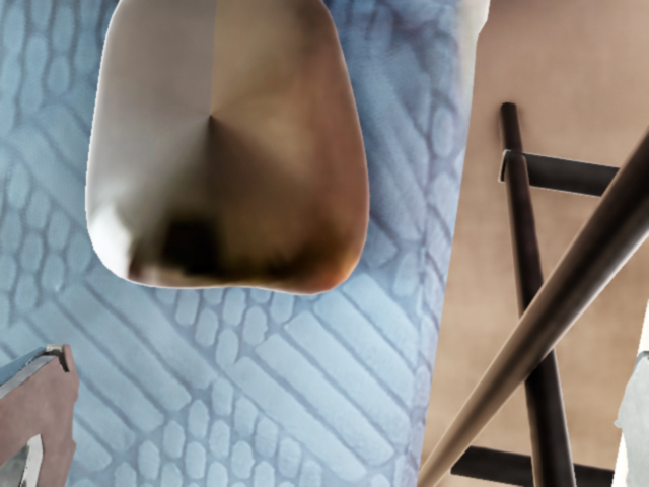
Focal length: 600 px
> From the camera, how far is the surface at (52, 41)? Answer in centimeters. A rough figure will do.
21 centimeters
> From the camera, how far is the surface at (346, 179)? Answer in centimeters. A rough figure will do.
18 centimeters
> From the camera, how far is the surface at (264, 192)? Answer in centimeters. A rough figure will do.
17 centimeters
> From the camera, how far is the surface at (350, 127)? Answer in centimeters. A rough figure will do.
18 centimeters
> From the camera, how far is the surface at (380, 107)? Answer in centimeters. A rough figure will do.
21 centimeters
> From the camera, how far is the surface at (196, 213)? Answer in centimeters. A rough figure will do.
16 centimeters
